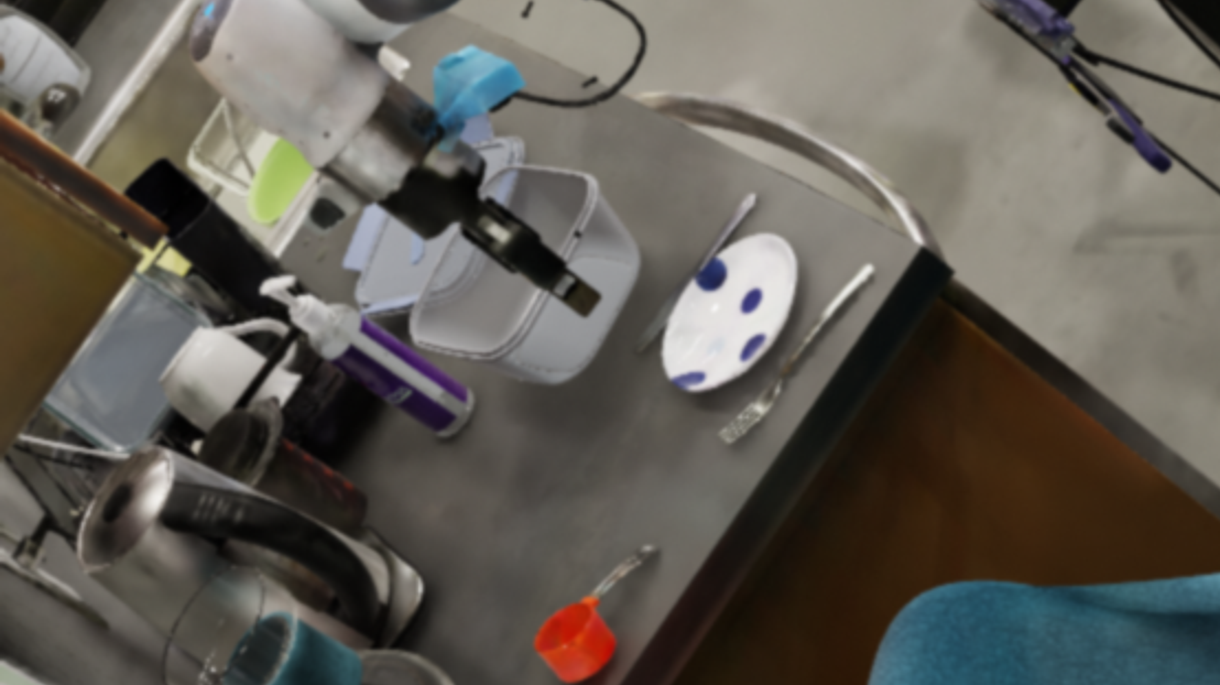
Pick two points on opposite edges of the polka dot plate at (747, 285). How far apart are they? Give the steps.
Actual span ≈ 13.8 cm
Edge pixels: (681, 387), (781, 238)
Span in pixels = √((781 − 681)² + (387 − 238)²) = 179 px
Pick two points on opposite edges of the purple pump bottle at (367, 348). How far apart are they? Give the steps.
Actual span ≈ 4.8 cm
Edge pixels: (348, 376), (381, 328)
Span in pixels = √((381 − 348)² + (376 − 328)²) = 58 px
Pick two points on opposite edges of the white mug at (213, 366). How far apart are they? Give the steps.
Actual span ≈ 9.9 cm
Edge pixels: (180, 412), (248, 321)
Span in pixels = √((248 − 180)² + (412 − 321)²) = 114 px
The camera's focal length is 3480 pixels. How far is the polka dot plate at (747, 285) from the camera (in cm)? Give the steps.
Distance = focal length × actual span ÷ span in pixels = 3480 × 13.8 ÷ 179 = 268.3 cm
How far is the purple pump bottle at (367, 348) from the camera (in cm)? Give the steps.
Distance = focal length × actual span ÷ span in pixels = 3480 × 4.8 ÷ 58 = 288.0 cm
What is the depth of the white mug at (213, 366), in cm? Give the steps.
Distance = focal length × actual span ÷ span in pixels = 3480 × 9.9 ÷ 114 = 302.2 cm
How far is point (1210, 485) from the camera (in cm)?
288.9
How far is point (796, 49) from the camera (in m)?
4.53
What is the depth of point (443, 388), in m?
2.88
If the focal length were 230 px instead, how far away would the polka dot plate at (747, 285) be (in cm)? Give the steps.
Distance = focal length × actual span ÷ span in pixels = 230 × 13.8 ÷ 179 = 17.7 cm
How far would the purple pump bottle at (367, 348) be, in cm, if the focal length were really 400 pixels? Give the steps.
Distance = focal length × actual span ÷ span in pixels = 400 × 4.8 ÷ 58 = 33.1 cm
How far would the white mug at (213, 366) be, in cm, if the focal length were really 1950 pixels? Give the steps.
Distance = focal length × actual span ÷ span in pixels = 1950 × 9.9 ÷ 114 = 169.3 cm
